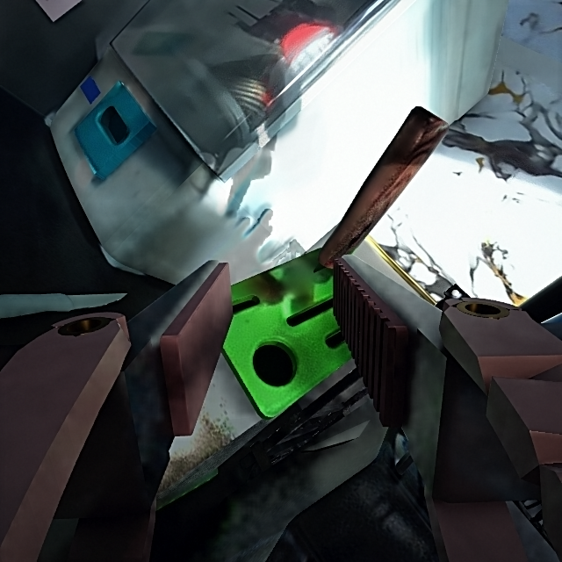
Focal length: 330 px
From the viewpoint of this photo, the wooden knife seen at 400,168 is 0.17 meters away.
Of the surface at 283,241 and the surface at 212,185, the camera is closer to the surface at 212,185.
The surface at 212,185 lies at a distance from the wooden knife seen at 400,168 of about 0.30 meters.
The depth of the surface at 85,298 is 0.32 meters.
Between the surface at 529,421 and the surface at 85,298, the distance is 0.37 meters.
